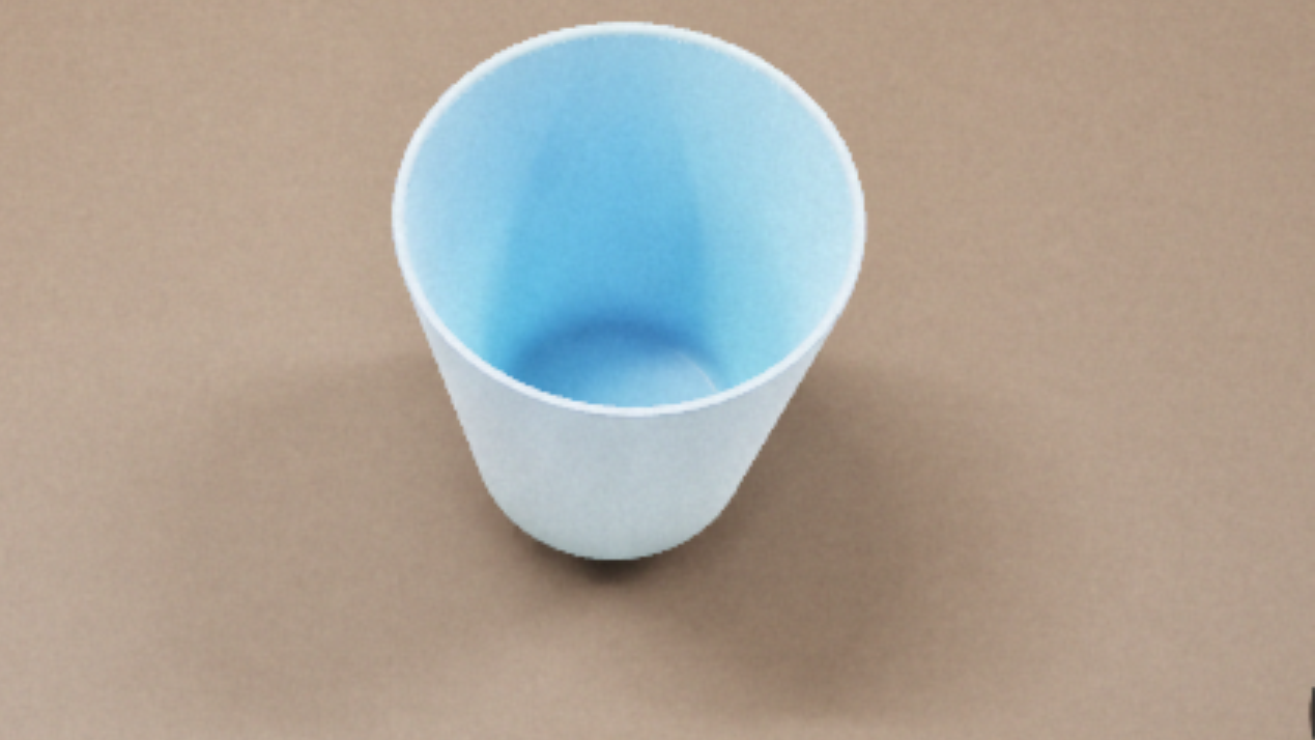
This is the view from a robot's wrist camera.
### Exceeds 20cm in width: the light blue cup?
No.

### Give the depth of the light blue cup relative to the camera. Report lengths in centimetres. Number only.
35.6

